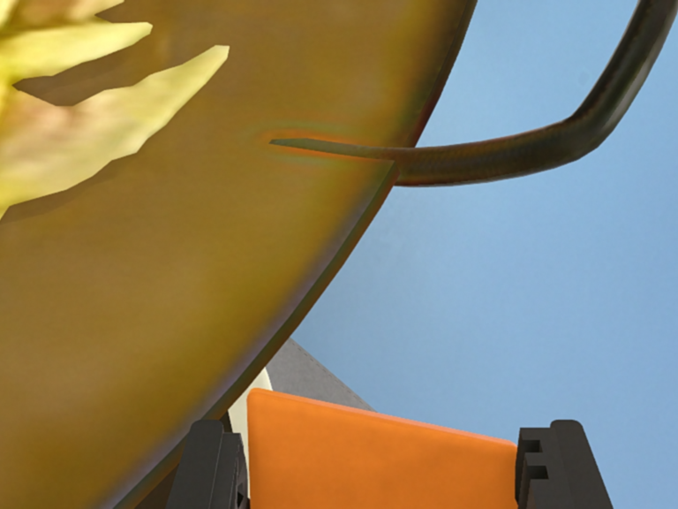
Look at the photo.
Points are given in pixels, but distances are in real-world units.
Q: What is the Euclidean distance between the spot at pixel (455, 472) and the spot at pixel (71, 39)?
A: 7.0 in
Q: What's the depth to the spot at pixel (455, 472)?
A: 4.3 in
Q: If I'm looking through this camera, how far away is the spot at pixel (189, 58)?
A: 9.3 in
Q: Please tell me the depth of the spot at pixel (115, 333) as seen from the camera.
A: 6.9 in
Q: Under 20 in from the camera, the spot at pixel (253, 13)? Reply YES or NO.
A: YES
